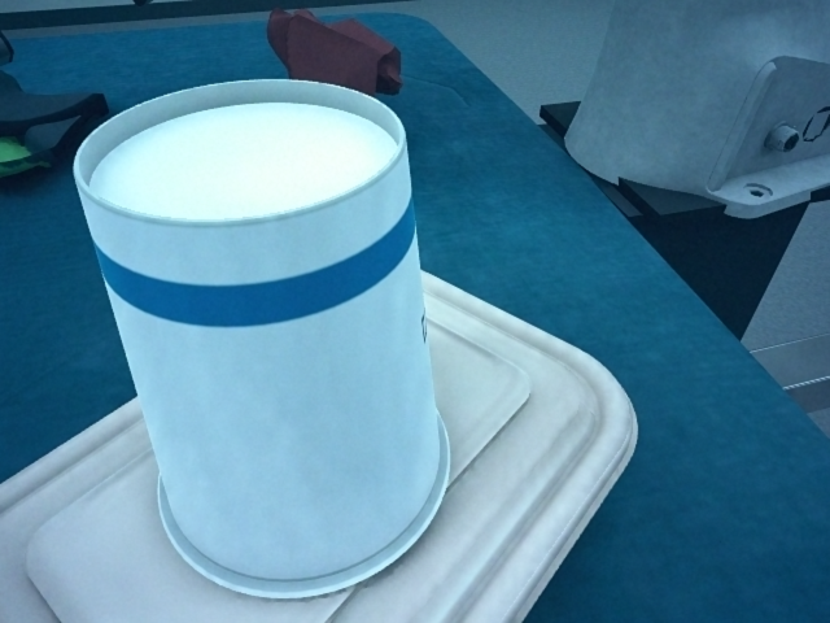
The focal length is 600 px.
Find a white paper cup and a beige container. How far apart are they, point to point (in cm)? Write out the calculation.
White paper cup: pixel (258, 319), depth ≈ 8.5 cm
Beige container: pixel (573, 535), depth ≈ 14.9 cm
Offset across the image ≈ 8.3 cm
Depth offset = 14.9 - 8.5 = 6.4 cm
Total distance = √(offset across the image² + depth offset²) = √(8.3² + 6.4²) = 10.5 cm
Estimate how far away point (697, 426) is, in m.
0.243
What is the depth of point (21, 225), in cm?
35.5
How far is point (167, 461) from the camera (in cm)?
11.3
